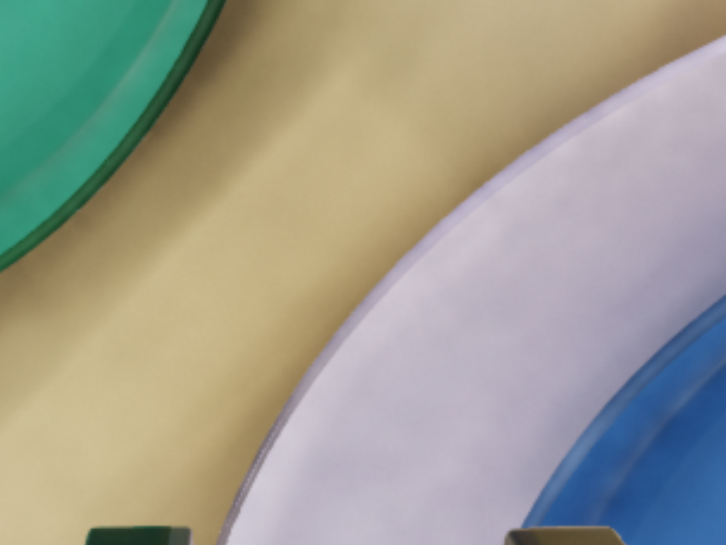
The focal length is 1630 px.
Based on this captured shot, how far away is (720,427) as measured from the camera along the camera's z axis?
7.77 inches

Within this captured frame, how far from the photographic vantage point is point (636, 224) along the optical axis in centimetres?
18.2

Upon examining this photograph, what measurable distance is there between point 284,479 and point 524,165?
0.164ft

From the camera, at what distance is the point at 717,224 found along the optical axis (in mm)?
184

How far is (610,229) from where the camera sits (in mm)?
182

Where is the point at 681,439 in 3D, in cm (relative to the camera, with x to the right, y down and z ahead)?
(3.8, 2.0, 19.8)

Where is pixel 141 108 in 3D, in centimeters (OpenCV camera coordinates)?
(-2.6, -1.9, 18.7)

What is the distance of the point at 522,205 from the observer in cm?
17.8

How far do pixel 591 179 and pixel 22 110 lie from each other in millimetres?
76

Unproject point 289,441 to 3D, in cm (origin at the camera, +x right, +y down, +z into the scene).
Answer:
(-0.9, 2.0, 19.4)

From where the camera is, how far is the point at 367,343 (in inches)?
7.39

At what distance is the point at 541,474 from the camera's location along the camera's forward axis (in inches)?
8.05

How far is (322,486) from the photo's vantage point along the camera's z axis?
0.198 metres

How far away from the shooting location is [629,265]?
7.36 inches
